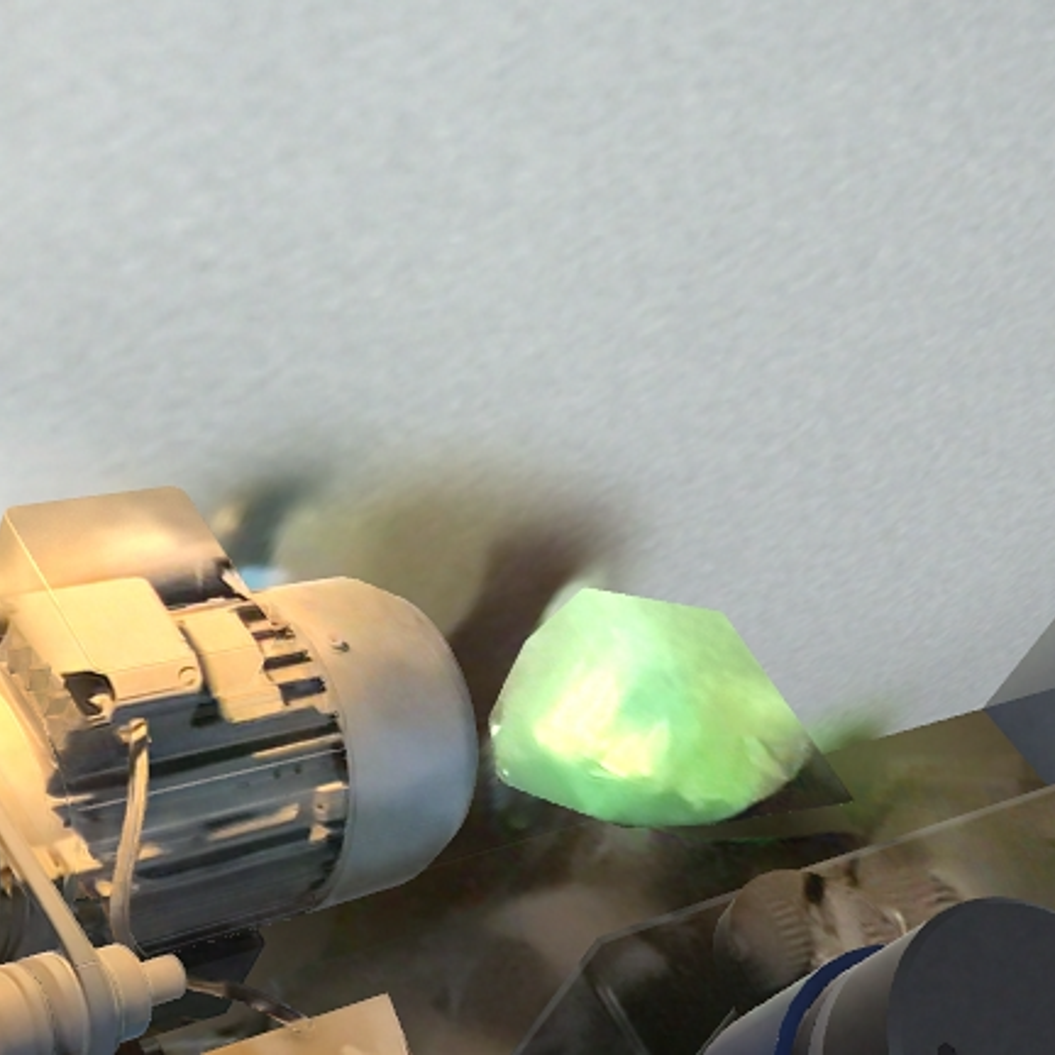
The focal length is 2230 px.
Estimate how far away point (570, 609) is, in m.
1.745
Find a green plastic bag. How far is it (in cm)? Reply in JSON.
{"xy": [675, 692], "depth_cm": 168.7}
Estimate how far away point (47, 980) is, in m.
0.967
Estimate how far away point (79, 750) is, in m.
1.092
